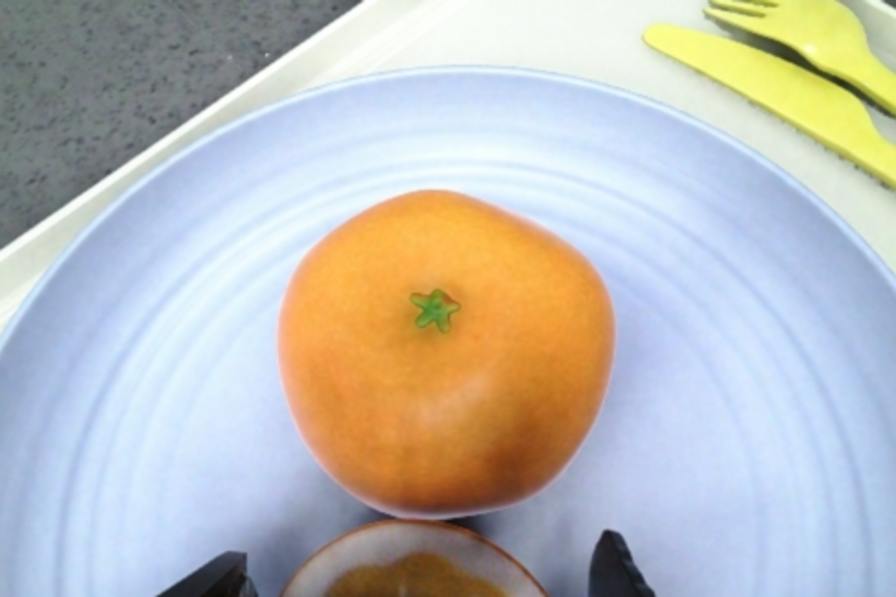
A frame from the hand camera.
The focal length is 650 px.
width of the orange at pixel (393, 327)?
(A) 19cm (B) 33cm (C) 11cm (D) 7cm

D

